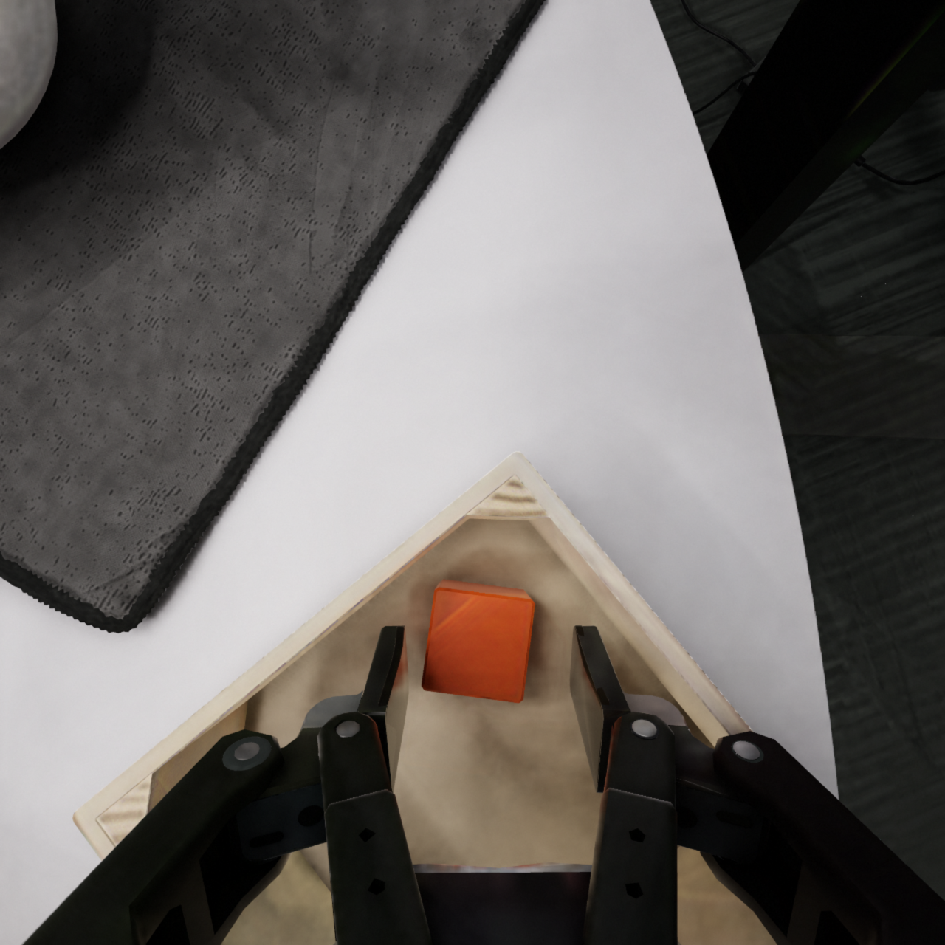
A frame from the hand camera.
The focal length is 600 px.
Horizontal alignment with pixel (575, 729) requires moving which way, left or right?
right
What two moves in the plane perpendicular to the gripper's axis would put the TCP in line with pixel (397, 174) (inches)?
left: 1.2; up: 5.3
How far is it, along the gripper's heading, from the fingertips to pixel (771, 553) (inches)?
1.5
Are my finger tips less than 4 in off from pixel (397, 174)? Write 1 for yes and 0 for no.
0
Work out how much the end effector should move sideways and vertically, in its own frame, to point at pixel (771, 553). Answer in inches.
right: 3.8; up: 0.5
